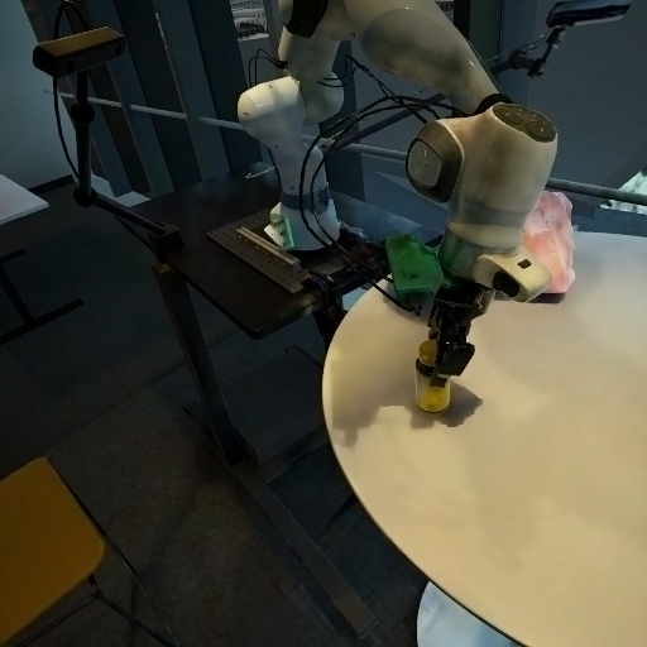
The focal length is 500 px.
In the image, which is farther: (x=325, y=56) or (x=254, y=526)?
(x=254, y=526)

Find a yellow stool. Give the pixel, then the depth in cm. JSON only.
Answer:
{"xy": [37, 547], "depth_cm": 104.0}

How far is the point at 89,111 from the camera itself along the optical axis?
0.721m

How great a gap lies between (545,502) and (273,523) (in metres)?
1.252

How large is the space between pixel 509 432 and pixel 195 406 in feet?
5.606

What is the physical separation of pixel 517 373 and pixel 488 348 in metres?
0.071

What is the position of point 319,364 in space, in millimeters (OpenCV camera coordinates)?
(-21, 191, 2303)

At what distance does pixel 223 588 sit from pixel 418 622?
2.103 feet

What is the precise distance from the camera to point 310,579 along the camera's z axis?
5.356 ft

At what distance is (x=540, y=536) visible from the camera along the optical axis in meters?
0.570

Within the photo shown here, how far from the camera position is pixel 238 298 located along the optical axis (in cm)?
117.8

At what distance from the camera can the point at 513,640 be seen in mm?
493

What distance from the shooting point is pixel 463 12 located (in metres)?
1.556

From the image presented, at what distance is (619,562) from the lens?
1.764 ft

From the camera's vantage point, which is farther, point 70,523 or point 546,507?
point 70,523

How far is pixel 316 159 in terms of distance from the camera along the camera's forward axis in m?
1.148

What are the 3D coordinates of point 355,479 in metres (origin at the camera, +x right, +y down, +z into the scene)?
(0.043, 0.207, 0.657)

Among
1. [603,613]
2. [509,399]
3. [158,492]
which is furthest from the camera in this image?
[158,492]
